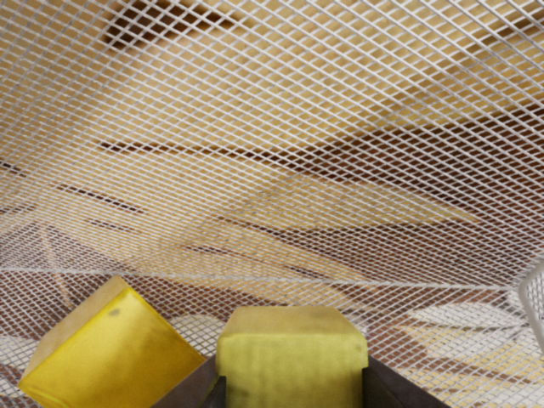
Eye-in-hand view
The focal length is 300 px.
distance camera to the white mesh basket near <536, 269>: 95 millimetres
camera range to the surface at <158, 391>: 79 millimetres
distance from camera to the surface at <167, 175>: 82 millimetres
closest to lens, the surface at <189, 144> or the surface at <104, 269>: the surface at <189, 144>
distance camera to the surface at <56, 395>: 68 millimetres
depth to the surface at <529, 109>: 64 millimetres
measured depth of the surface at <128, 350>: 77 millimetres
